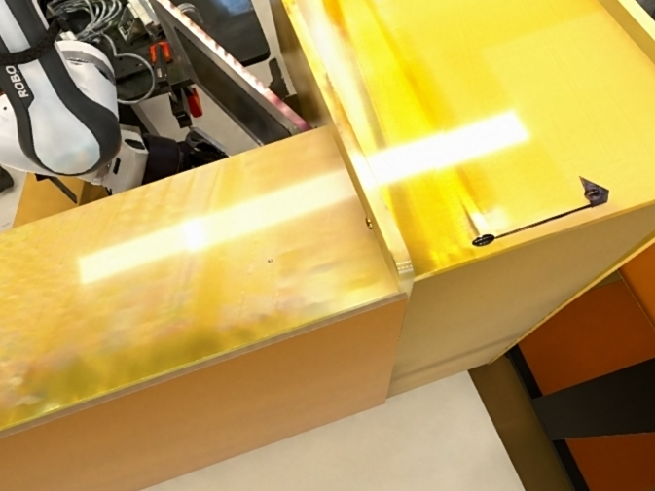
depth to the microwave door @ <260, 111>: 21.2 in
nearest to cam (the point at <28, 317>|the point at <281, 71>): the point at <28, 317>
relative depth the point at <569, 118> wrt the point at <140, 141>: -9.2 in
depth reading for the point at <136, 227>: 17.4 in
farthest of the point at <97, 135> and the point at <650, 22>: the point at <97, 135>
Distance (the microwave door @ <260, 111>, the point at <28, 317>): 11.2 in
